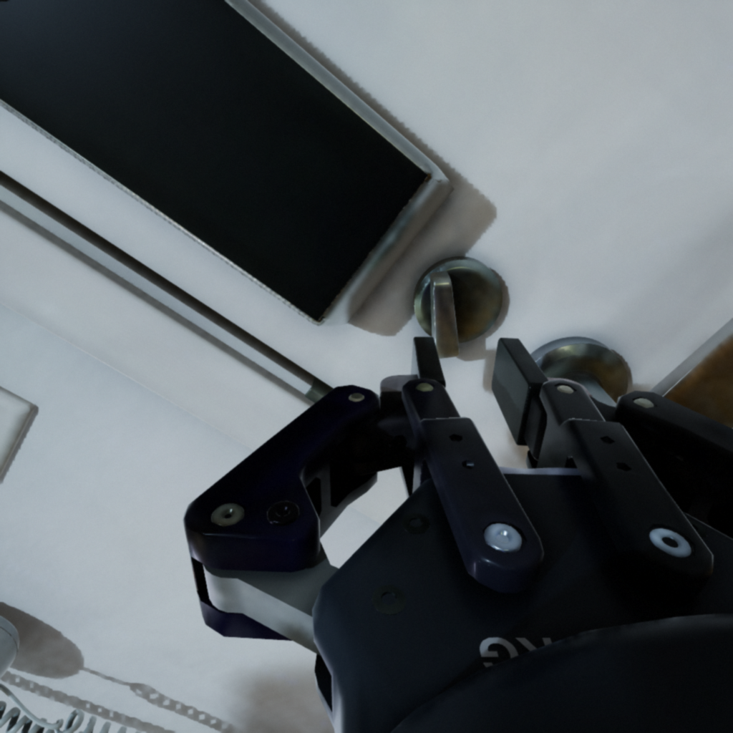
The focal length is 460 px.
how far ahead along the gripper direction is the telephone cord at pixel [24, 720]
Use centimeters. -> 1.7 centimetres
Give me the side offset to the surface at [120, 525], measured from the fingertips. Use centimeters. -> left by 17.4 centimetres
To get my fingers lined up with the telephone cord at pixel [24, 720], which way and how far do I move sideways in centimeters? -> left by 26.4 centimetres
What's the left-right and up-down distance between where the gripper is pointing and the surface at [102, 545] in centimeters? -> left by 18.9 centimetres, down by 13.8 centimetres
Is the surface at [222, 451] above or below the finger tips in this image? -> below
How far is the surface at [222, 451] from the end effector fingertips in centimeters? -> 13.5 centimetres
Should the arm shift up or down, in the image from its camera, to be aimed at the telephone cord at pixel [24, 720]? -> down
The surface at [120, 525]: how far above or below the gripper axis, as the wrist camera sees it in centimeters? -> down by 12.2 centimetres
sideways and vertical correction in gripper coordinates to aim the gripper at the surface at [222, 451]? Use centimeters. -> left by 10.9 centimetres, down by 7.0 centimetres
